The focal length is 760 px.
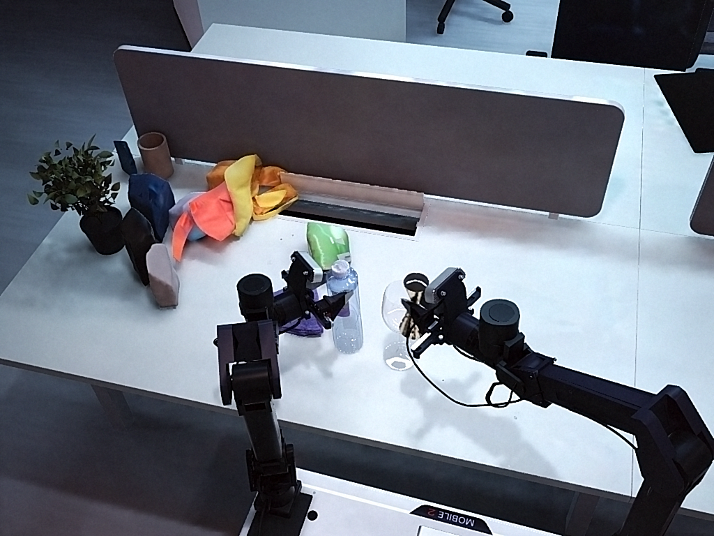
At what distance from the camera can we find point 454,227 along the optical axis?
1834 mm

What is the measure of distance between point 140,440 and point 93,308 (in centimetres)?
76.0

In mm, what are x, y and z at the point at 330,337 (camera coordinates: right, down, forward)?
(-56, 148, 1618)

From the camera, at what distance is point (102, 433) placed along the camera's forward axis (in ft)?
7.691

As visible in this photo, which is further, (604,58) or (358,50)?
(604,58)

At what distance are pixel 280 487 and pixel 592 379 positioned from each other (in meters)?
0.568

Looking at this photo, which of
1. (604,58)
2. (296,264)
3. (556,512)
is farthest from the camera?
(604,58)

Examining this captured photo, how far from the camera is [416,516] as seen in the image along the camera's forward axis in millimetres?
1334

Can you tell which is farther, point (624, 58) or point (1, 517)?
point (624, 58)

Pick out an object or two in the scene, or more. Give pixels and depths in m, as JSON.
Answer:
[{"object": "potted plant", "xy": [102, 228], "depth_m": 1.781}, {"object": "coral cloth", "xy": [214, 204], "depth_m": 1.789}, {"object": "gold jigger", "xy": [420, 281], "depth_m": 1.270}, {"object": "pinkish-beige faceted block", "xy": [169, 284], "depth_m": 1.642}]

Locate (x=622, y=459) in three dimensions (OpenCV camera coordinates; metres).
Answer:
(0.488, 0.352, 1.393)

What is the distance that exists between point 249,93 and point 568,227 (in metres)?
0.828

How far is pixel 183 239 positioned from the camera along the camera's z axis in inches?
68.90

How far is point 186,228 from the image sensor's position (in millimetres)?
1762

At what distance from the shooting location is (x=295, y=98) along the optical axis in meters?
1.783

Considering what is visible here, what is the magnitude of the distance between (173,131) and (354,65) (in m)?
0.662

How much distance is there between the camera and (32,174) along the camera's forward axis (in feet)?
5.245

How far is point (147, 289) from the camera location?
5.696 ft
